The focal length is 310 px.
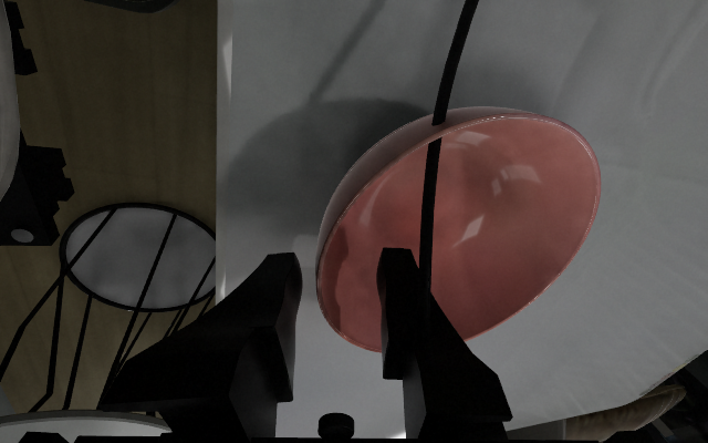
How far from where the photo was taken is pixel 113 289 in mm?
1044

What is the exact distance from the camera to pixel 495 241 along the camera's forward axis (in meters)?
0.186

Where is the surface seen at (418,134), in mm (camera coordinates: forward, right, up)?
(101, 21, 28)

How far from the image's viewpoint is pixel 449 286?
0.637ft

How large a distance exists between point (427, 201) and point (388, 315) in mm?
41

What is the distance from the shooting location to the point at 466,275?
193 mm

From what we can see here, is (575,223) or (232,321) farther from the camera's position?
(575,223)

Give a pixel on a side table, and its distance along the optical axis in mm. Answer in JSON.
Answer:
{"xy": [177, 260], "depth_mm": 1041}

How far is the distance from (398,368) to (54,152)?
22.0 cm

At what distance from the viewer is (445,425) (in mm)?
80

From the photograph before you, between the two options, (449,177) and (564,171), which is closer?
(564,171)

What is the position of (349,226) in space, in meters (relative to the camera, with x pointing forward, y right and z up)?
(0.165, -0.003, -0.003)

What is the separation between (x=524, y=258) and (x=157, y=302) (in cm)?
127.3

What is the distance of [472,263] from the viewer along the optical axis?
193 millimetres

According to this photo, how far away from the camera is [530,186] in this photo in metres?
0.161

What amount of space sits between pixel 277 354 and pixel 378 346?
78mm

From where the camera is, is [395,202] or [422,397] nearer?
[422,397]

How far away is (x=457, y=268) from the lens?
19.5 centimetres
